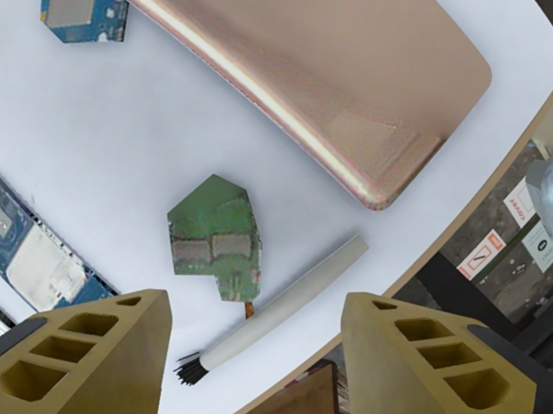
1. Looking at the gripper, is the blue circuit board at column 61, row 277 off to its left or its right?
Left.
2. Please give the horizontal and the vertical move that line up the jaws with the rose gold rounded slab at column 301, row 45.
Right by 0.015 m; up by 0.066 m.
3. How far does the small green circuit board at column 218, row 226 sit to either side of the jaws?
Left by 0.017 m.
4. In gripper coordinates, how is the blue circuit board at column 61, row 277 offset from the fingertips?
Left by 0.094 m; down by 0.031 m; forward by 0.041 m.
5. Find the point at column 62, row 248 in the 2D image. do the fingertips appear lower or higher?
Lower.
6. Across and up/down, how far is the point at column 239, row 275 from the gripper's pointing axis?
Left by 0.008 m; down by 0.026 m.
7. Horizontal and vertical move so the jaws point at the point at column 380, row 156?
Right by 0.048 m; up by 0.026 m.
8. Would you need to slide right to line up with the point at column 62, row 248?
No.
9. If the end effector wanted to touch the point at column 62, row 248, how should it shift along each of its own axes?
Left by 0.091 m; down by 0.017 m; forward by 0.046 m.
